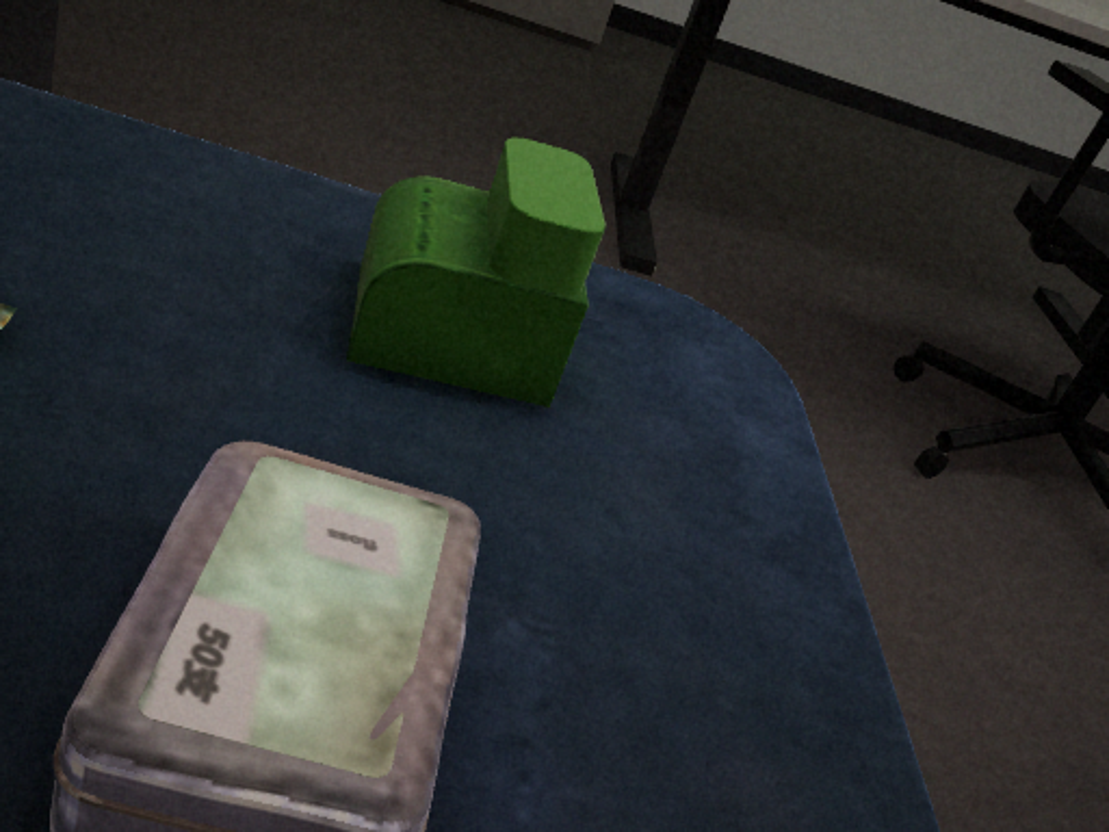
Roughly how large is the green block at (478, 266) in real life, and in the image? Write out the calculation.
Actual span ≈ 8.0 cm
Edge pixels: (451, 385), (508, 138)
Apparent span = sqrt((508 - 451)^2 + (385 - 138)^2) = 253 px
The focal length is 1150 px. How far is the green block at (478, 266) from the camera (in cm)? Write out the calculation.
Depth = focal length * actual span / apparent span = 1150 * 8.0 / 253 = 36.4 cm
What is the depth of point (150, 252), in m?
0.356
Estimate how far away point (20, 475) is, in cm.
26.0
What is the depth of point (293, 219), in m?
0.404
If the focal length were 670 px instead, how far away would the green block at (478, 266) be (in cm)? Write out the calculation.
Depth = focal length * actual span / apparent span = 670 * 8.0 / 253 = 21.2 cm
